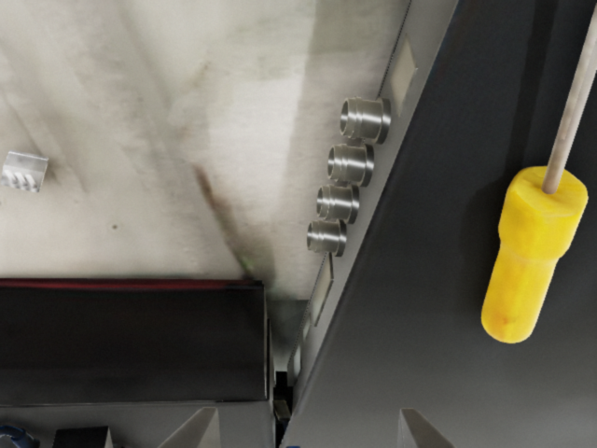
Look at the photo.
Prompt: Operator check: the small grey connector left or right of TCP? Tell me briefly.
Response: Left!

Prompt: How far left or right should I steer the arm to line up with the small yellow screwdriver? Measure in cm. Tell me briefly.
Response: Best guess: 4.6 centimeters to the right.

Prompt: Sideways adjustment for the surface at (196,247)? Measure in cm. Tell me briefly.
Response: 4.0 centimeters to the left, more or less.

Prompt: How long is a straight line from the fingertips to the surface at (138,119)? Measure in cm. Tell me briefly.
Response: Around 10.2 centimeters, I'd say.

